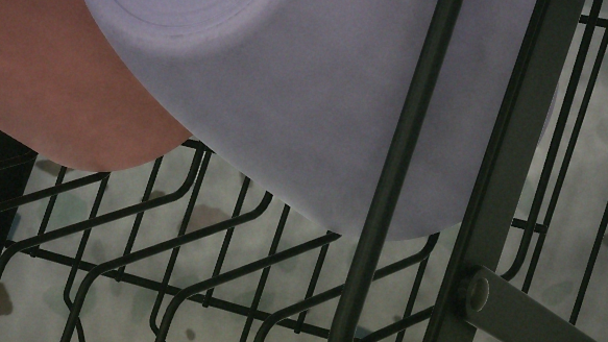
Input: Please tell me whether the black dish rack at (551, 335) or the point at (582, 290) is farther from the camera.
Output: the point at (582, 290)
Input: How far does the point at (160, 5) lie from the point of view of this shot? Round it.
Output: 45cm
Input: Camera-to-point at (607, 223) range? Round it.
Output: 70cm
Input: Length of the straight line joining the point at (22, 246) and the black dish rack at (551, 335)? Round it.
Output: 12cm
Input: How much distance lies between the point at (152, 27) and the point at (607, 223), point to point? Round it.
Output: 28cm
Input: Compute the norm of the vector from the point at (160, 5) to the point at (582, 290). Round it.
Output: 28cm
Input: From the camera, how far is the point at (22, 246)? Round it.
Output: 51cm
